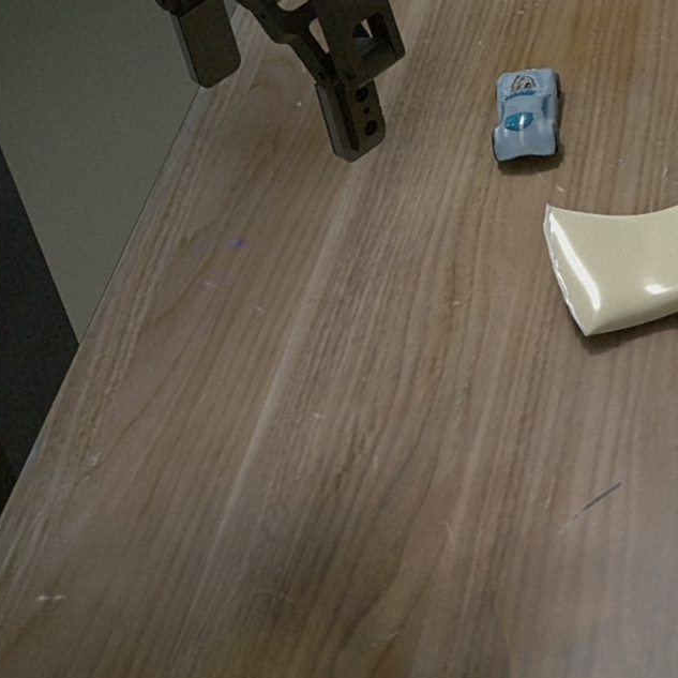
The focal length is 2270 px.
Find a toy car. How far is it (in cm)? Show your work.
Location: (540, 101)
Edge pixels: (498, 114), (556, 114)
Size in the image = 556 - 498 = 58 px
Actual size: about 3.1 cm
Depth = focal length * actual size / size in the image = 2270 * 3.1 / 58 = 121.3 cm
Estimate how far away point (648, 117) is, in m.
1.183
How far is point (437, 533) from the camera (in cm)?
98.5
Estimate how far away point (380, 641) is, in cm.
94.4
